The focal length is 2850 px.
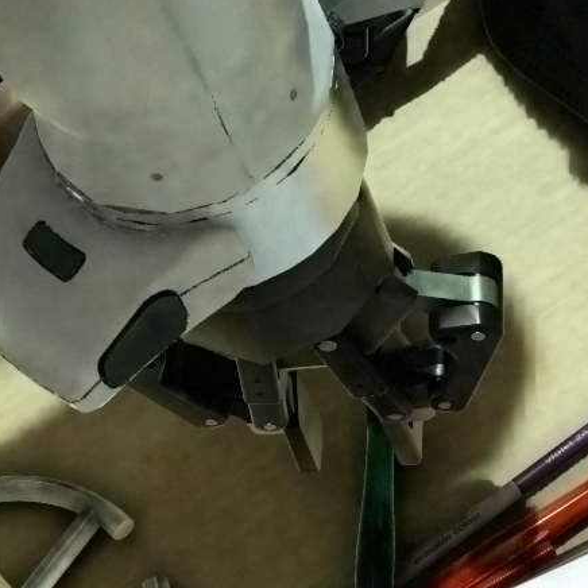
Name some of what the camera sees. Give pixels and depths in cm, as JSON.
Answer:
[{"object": "green pen", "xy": [368, 587], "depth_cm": 97.2}]

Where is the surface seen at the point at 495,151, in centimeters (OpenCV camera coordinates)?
(7.5, -5.3, 106.5)

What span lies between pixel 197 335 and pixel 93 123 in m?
0.14

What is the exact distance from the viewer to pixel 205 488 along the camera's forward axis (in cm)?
102.8

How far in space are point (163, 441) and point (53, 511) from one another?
4.8 centimetres

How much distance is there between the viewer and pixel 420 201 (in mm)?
1063

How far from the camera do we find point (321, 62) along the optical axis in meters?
0.78

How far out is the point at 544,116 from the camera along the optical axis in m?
1.07

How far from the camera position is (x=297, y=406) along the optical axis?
965 millimetres

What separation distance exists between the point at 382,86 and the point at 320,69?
311 millimetres

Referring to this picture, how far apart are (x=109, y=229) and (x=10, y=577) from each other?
0.876 ft

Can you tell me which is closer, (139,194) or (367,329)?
(139,194)

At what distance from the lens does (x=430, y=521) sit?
3.278 ft

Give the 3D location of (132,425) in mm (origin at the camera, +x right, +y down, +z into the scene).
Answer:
(-59, 48, 1049)

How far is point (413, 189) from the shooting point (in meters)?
1.07

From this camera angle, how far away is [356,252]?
2.808 feet
